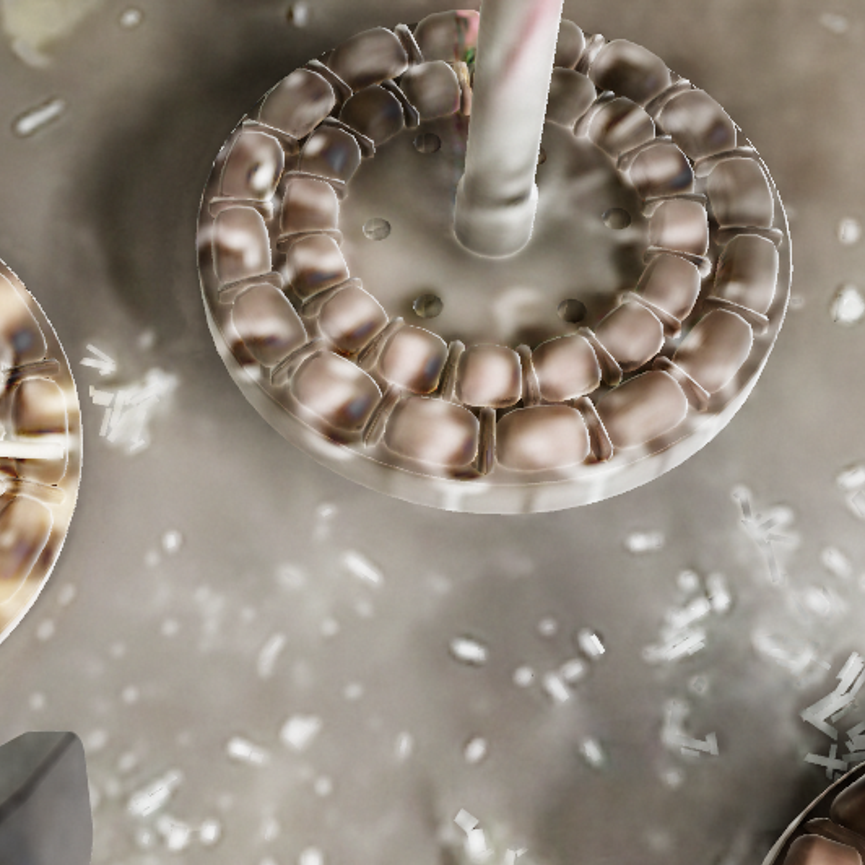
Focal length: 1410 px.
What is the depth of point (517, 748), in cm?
33.8
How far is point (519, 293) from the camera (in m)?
0.320
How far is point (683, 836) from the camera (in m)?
0.331
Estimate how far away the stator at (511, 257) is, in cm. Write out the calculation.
Actual span ≈ 13.4 cm
Endpoints: (211, 334), (776, 190)
Span in the image = sqrt((776 - 211)^2 + (334 - 190)^2) = 583 px
Depth = focal length * actual span / span in the image = 1410 * 13.4 / 583 = 32.4 cm
